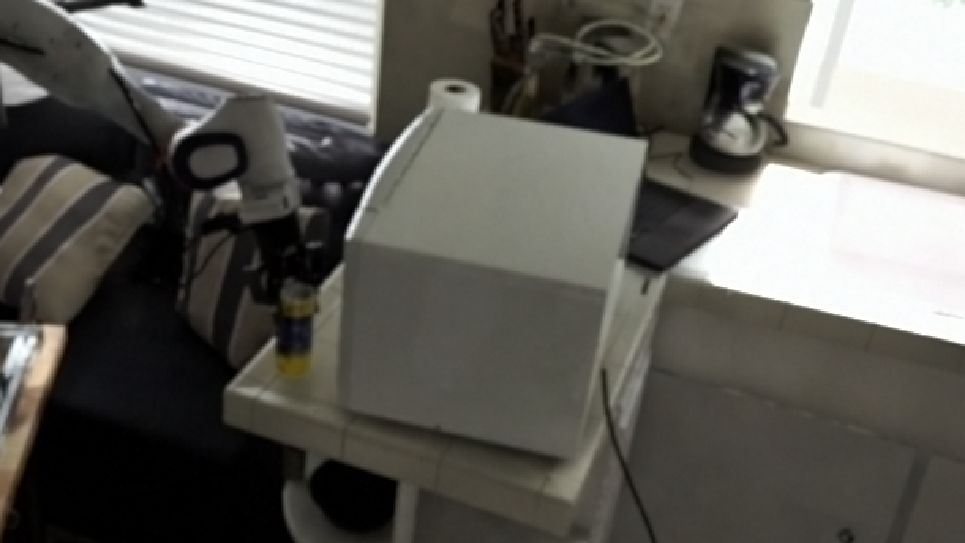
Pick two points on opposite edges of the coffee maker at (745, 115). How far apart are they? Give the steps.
True size ≈ 26.2 cm
Edge pixels: (729, 174), (763, 55)
Size in the image = √((763 - 729)² + (174 - 55)²) = 124 px
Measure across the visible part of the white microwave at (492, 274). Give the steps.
True size ≈ 38.6 cm
Edge pixels: (344, 241), (615, 302)
Size in the image = √((615 - 344)² + (302 - 241)²) = 278 px
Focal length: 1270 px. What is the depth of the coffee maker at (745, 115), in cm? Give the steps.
Distance from the camera = focal length × true size / size in the image = 1270 × 26.2 / 124 = 268.3 cm
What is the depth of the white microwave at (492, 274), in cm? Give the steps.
Distance from the camera = focal length × true size / size in the image = 1270 × 38.6 / 278 = 176.3 cm
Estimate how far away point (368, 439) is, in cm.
190.4
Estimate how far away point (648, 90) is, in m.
2.906
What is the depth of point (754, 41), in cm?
275.7
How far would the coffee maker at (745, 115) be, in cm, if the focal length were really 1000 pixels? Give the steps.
Distance from the camera = focal length × true size / size in the image = 1000 × 26.2 / 124 = 211.3 cm
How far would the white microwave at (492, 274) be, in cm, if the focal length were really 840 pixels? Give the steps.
Distance from the camera = focal length × true size / size in the image = 840 × 38.6 / 278 = 116.6 cm
